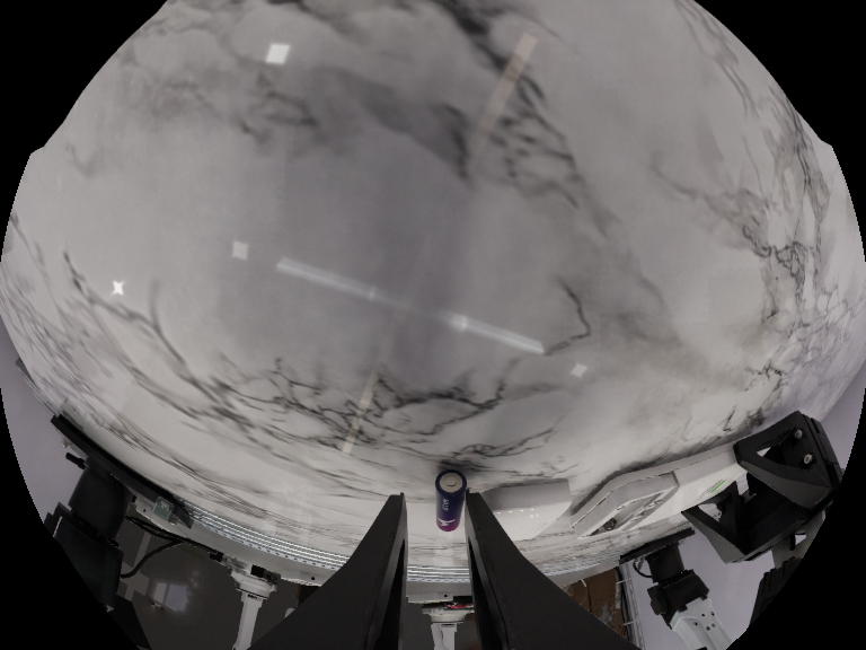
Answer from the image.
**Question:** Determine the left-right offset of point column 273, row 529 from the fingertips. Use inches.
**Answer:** It comes to 4.7 in to the left.

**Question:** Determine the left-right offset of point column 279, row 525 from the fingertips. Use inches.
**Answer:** It comes to 4.1 in to the left.

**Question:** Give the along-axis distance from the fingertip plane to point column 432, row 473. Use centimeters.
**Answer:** Roughly 0.9 cm ahead of the tips.

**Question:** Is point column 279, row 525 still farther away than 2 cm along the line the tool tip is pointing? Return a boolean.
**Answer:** true

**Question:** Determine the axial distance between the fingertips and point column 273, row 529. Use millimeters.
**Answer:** Around 42 mm to go.

